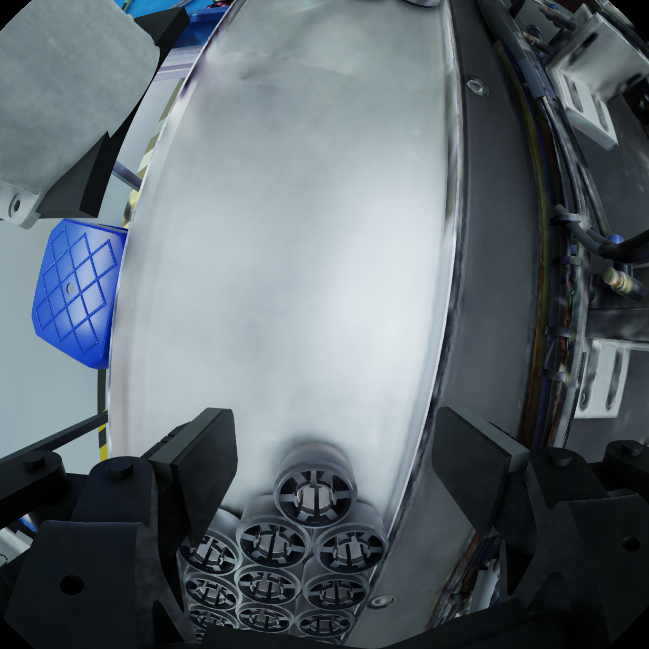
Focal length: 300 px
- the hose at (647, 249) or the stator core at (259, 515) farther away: stator core
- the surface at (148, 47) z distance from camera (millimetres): 102
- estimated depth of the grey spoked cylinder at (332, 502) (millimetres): 117
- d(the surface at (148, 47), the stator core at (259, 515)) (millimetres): 265
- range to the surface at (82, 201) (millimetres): 111
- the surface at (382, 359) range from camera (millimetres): 131
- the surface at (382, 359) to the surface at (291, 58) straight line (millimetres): 177
